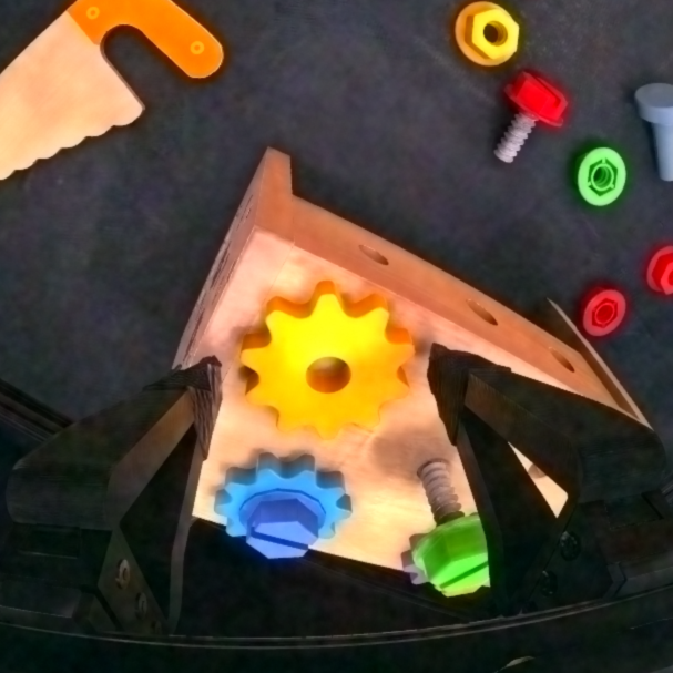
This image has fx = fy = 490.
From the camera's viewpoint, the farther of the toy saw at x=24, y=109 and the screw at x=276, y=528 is the toy saw.
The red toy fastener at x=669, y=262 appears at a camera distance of twenty-eight centimetres.
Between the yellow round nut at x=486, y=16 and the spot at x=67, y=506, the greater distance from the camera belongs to the yellow round nut at x=486, y=16.
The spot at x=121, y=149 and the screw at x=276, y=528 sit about twenty centimetres from each other.
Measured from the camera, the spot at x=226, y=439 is seventeen centimetres away.
